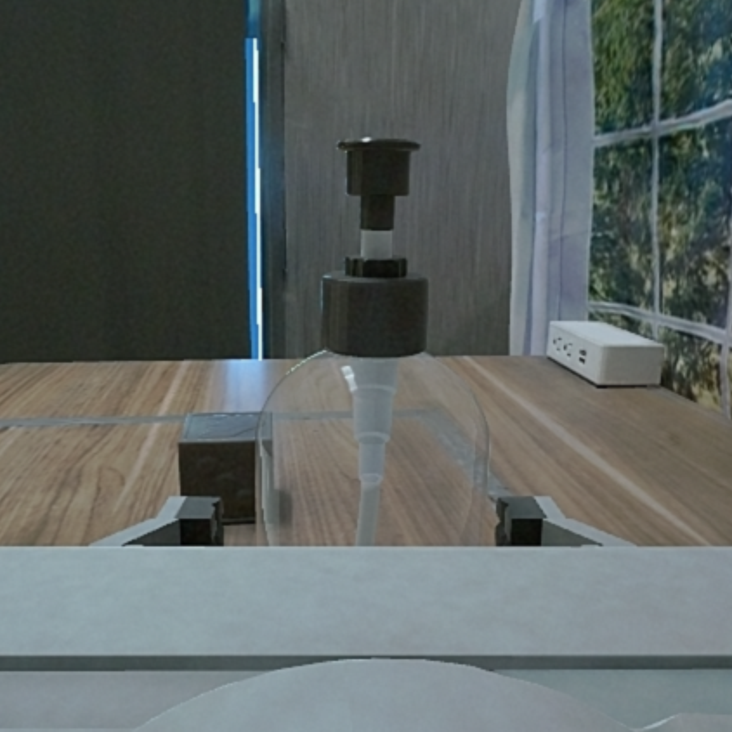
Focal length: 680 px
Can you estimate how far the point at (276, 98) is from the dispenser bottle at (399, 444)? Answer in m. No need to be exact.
About 1.87 m

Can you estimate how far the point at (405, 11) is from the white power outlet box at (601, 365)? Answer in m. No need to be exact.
About 1.52 m

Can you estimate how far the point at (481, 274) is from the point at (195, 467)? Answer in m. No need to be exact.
About 1.79 m

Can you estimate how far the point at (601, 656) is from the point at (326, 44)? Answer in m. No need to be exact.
About 1.99 m

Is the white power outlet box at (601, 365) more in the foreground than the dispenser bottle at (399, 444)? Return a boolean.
False

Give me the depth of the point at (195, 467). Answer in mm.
About 397 mm

